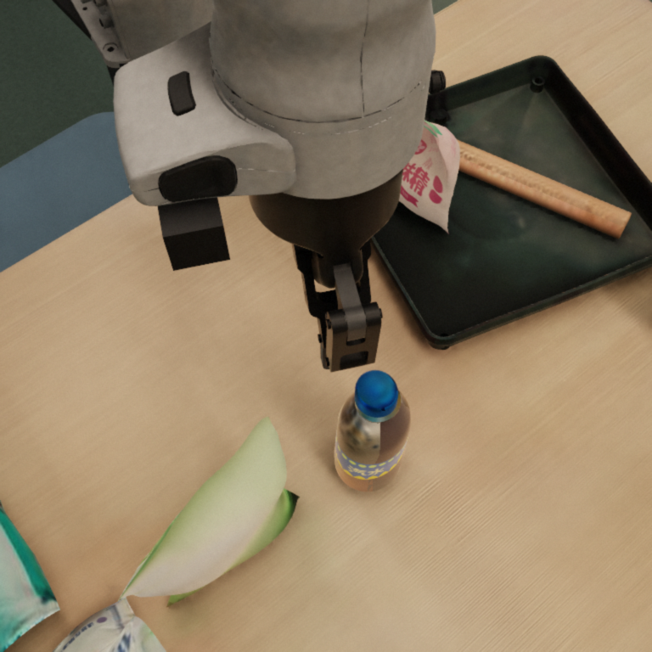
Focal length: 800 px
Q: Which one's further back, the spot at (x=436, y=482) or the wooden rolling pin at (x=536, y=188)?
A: The wooden rolling pin at (x=536, y=188)
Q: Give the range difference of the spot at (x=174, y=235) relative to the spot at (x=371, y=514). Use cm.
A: Approx. -35 cm
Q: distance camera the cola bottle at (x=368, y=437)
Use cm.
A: Approx. 58 cm
